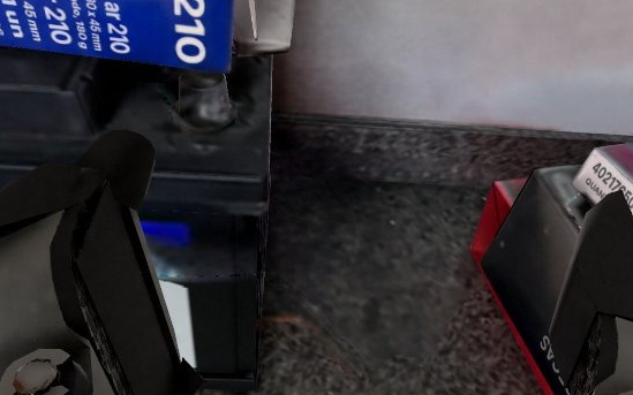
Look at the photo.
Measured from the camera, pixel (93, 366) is 3 inches away.
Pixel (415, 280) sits 16 inches from the camera.
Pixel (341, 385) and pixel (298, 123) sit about 7 inches from each other.
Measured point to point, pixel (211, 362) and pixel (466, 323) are 6 inches apart.
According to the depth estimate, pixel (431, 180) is 18 inches from the camera.
